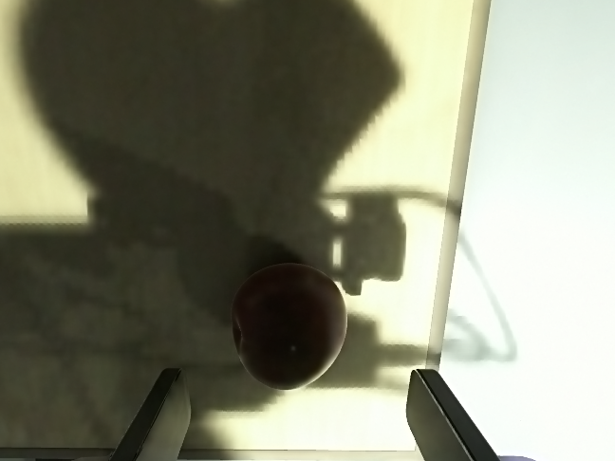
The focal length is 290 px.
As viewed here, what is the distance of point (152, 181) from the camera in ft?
0.45

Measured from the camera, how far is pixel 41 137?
12.7 centimetres

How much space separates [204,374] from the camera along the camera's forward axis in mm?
161

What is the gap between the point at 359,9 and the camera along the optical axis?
0.419ft

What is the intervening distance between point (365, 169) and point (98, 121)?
0.426 feet

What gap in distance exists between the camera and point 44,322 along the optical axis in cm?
14.7

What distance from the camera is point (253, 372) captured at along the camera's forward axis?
11.1 cm

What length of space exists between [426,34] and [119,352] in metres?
0.23

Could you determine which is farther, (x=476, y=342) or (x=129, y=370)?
(x=476, y=342)

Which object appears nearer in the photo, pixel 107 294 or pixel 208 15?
pixel 208 15

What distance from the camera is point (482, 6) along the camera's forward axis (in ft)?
0.43

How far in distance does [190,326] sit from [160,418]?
0.286ft

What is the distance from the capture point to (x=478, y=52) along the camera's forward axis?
0.445ft

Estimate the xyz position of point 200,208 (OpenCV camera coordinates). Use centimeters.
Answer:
(-5.6, -1.1, 14.1)

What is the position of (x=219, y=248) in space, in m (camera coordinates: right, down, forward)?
(-0.048, 0.010, 0.146)

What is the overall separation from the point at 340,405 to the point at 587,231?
0.21m

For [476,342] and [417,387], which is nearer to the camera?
[417,387]
